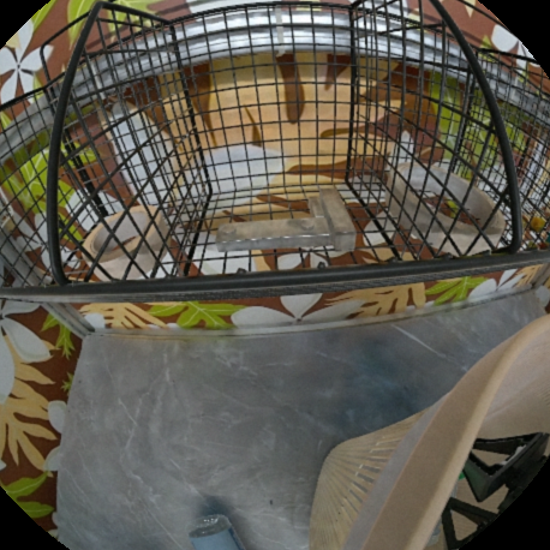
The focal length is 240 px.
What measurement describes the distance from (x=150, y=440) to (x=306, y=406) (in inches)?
9.60

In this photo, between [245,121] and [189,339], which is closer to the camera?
[245,121]

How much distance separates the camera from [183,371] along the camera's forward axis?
33.9 centimetres

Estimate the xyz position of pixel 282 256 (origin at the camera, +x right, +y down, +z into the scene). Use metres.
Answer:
(0.010, -0.023, 0.288)

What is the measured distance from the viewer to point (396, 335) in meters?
0.355

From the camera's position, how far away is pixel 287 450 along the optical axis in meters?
0.258

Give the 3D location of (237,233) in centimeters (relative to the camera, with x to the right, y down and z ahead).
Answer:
(-1.8, -2.0, 11.2)

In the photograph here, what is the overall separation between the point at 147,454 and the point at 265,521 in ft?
0.648

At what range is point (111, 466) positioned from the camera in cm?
22.1

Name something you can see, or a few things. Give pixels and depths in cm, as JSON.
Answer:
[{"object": "black wire basket", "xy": [332, 279], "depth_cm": 3.7}, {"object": "plastic bottle", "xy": [201, 526], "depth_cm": 15.0}]

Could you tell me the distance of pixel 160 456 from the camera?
9.69 inches

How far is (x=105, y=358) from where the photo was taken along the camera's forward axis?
1.145 feet

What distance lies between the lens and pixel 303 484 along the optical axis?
224 millimetres

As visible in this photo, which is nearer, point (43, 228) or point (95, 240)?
point (95, 240)

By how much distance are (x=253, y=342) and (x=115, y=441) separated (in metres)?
0.297

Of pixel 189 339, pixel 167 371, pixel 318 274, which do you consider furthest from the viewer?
pixel 189 339

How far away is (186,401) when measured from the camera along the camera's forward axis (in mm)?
307

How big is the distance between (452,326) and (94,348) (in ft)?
2.283
